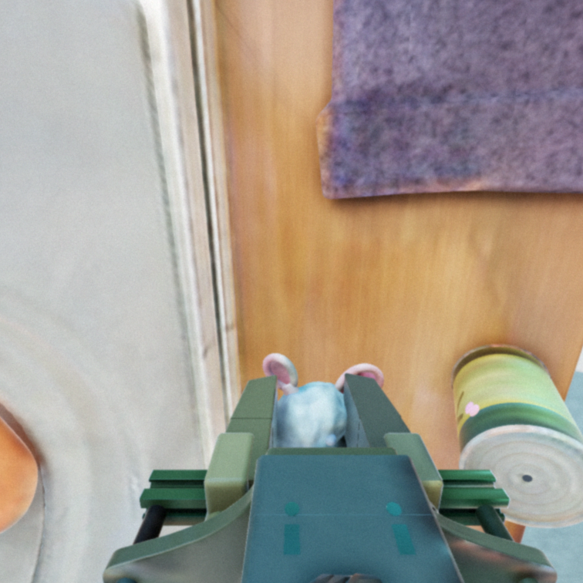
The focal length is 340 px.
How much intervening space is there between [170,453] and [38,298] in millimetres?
110

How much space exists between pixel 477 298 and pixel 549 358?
0.042 m

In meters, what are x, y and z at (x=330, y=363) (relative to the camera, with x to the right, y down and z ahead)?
(0.023, 0.042, 0.198)

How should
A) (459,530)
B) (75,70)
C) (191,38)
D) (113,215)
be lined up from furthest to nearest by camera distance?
1. (191,38)
2. (113,215)
3. (75,70)
4. (459,530)

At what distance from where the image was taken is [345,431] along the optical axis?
13.1 cm

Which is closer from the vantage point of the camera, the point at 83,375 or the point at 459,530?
the point at 459,530

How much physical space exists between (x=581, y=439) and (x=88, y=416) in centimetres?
19.0

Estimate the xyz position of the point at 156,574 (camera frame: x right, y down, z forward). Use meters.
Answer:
(-0.029, 0.061, 0.073)

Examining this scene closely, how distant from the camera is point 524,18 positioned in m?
0.113

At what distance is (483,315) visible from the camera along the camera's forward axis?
158 mm

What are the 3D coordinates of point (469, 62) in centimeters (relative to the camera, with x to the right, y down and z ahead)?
(6.5, -8.4, 12.2)

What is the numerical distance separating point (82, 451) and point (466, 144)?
21.3 cm

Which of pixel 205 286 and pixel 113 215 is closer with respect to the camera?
pixel 113 215

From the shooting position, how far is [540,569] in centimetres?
7.2

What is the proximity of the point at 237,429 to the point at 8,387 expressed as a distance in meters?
0.093

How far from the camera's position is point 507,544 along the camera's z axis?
0.242 ft

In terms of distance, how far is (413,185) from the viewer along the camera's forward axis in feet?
0.459

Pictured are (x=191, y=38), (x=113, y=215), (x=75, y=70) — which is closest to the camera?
(x=75, y=70)

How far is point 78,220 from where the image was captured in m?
0.113

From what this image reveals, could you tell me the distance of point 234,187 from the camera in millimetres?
181

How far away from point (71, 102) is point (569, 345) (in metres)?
0.214

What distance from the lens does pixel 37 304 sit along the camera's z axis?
0.343ft

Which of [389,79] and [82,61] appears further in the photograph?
[389,79]
